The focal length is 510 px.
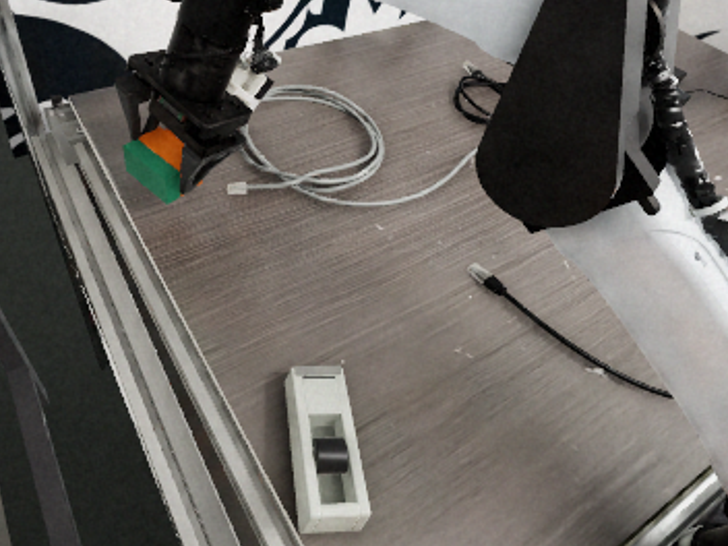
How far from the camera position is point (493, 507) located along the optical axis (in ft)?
1.42

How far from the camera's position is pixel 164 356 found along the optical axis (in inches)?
20.96

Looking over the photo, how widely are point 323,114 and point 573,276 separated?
360 millimetres

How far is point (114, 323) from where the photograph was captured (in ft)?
1.61

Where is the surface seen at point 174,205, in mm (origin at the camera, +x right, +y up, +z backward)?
(-211, 74, -530)

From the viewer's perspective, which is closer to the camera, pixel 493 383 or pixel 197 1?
pixel 197 1

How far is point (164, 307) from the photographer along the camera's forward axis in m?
0.47

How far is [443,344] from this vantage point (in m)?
0.51

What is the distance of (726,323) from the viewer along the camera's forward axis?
0.29 m

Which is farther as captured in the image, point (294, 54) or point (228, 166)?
point (294, 54)

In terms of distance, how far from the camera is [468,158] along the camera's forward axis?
2.250ft

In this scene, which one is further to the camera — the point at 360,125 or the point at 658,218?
the point at 360,125

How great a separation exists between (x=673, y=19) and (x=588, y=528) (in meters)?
0.36

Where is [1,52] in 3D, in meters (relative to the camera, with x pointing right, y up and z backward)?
(-0.428, 0.260, -0.512)

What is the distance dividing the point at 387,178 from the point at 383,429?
0.31 m

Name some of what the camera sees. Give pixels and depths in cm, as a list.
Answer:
- black network cable [497,288]: 55.7 cm
- white tape dispenser [327,478]: 40.1 cm
- black coiled cable [462,85]: 77.6 cm
- orange green block [158,183]: 45.1 cm
- grey coiled network cable [375,162]: 62.6 cm

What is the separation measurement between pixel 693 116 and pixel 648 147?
0.70m

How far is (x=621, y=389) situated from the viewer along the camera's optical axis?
0.53 meters
